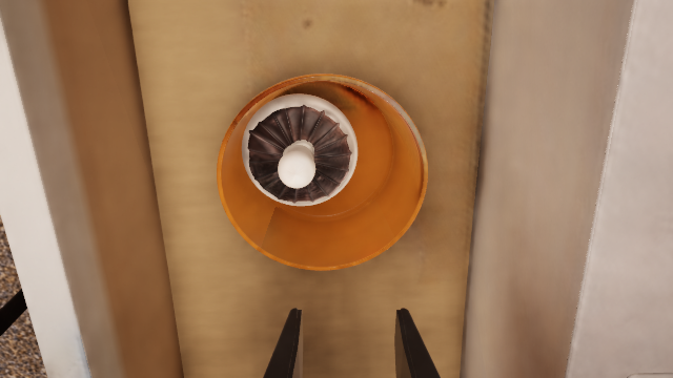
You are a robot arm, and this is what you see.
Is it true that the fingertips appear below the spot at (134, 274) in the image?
Yep.
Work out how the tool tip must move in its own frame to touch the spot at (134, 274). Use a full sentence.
You'd move 8.3 centimetres to the left, 2.3 centimetres down and 5.6 centimetres forward.
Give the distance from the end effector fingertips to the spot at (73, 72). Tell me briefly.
Around 11.2 centimetres to the spot at (73, 72).
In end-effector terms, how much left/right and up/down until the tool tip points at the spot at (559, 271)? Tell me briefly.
Shift it 6.2 centimetres to the right and 0.6 centimetres up.
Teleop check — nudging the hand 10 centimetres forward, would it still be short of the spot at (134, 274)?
Nope
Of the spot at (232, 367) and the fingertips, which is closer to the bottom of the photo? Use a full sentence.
The spot at (232, 367) is nearer the bottom of the photo than the fingertips.
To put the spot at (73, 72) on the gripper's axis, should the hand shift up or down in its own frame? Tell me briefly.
Move the gripper up.
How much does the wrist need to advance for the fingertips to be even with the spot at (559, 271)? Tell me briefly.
About 1.7 centimetres, forward only.
